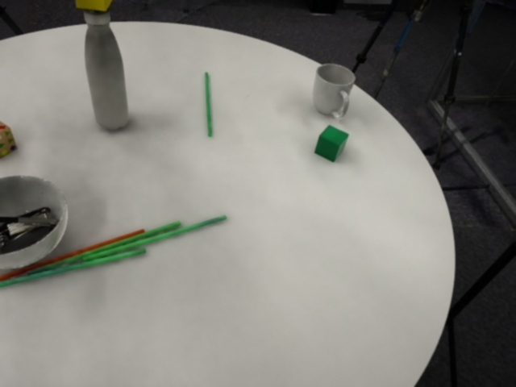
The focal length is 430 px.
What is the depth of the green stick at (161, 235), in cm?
71.3
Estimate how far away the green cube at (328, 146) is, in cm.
92.7
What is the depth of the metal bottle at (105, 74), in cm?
80.2
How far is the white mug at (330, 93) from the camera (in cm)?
100.9
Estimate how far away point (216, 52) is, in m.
1.182
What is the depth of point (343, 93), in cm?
96.1
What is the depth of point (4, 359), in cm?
56.8
